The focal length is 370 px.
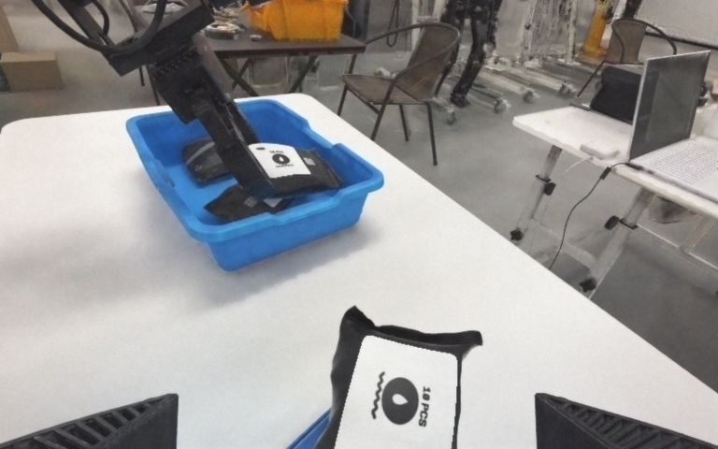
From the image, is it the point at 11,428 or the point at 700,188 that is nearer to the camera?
the point at 11,428

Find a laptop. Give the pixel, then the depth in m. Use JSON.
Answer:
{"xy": [667, 79], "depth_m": 0.894}

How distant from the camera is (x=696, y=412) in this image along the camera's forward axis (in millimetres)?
337

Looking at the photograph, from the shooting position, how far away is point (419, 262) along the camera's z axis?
464mm

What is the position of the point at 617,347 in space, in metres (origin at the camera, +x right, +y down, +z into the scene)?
(0.268, 0.127, 0.388)

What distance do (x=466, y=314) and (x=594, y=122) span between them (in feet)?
3.39

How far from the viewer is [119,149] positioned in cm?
61.6

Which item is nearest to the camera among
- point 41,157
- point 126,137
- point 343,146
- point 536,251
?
point 343,146

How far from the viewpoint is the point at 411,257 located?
1.542 feet

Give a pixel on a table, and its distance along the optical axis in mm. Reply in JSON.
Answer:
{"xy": [564, 136], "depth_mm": 1020}

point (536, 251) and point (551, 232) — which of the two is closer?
point (551, 232)

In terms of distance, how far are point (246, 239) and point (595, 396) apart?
1.194 ft

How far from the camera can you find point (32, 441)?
82 millimetres

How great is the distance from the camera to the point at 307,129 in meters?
0.58

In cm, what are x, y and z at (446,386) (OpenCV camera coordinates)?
(4.7, 8.7, 20.1)

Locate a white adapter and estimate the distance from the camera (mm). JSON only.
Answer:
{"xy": [605, 151], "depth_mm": 918}

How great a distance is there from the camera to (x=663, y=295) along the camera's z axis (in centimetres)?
160.3

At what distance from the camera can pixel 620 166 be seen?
0.90 m

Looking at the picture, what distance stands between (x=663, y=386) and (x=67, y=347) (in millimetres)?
548

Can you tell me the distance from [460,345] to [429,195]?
1.284ft
